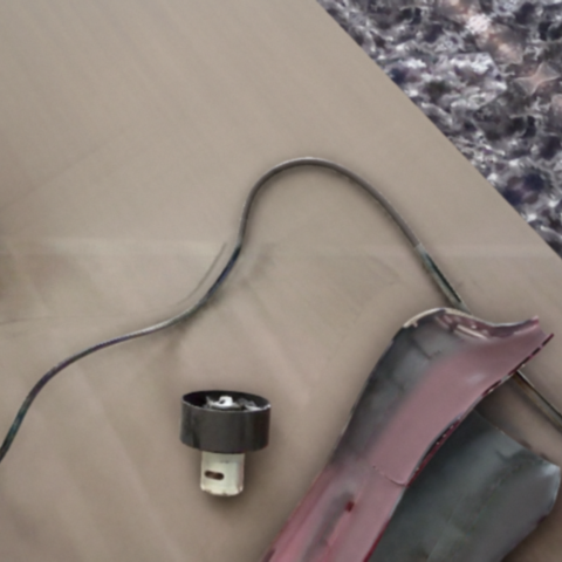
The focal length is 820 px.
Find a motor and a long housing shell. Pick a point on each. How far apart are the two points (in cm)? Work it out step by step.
Motor: at (206, 429), depth ≈ 45.9 cm
Long housing shell: at (447, 347), depth ≈ 49.5 cm
Difference across the image ≈ 15.1 cm
Depth difference = 49.5 - 45.9 = 3.6 cm
Straight-line distance = sqrt(difference across the image^2 + depth difference^2) = sqrt(15.1^2 + 3.6^2) = 15.5 cm
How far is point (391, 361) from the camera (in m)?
0.490
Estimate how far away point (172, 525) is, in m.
0.496
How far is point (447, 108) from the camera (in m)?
1.387
